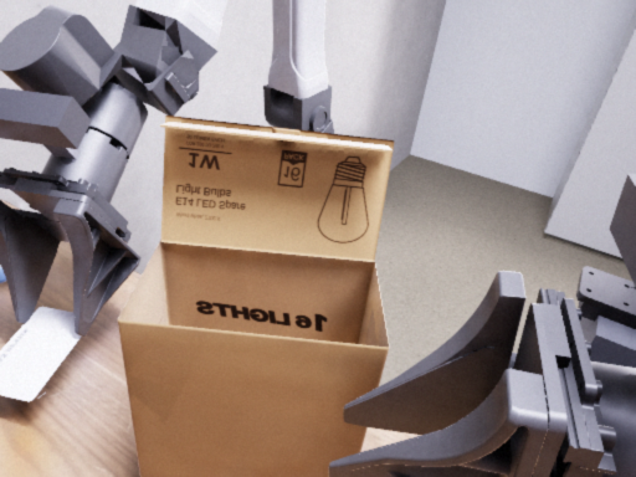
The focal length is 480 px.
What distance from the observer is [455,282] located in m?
2.015

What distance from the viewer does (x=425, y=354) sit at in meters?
1.661

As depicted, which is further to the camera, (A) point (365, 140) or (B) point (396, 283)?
(B) point (396, 283)

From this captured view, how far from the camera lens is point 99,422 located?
381 mm

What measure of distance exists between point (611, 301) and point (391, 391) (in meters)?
0.428

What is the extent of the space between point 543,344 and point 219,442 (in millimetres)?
224

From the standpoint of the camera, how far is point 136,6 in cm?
43.6

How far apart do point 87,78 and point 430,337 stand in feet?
5.094

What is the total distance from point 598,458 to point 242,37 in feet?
4.281

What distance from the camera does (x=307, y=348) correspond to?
269 millimetres

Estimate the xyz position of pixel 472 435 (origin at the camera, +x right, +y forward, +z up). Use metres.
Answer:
(0.057, 0.178, -0.073)

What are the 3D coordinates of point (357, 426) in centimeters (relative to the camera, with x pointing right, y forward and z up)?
(2.5, 30.9, -12.0)

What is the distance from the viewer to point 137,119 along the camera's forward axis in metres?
0.432

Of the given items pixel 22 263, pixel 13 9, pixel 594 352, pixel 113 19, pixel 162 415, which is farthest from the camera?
pixel 113 19

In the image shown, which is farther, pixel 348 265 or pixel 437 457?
pixel 348 265

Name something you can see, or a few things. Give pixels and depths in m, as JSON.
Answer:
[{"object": "white card", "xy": [20, 379], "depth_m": 0.370}]

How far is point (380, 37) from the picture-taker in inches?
79.74

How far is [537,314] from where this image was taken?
0.626ft
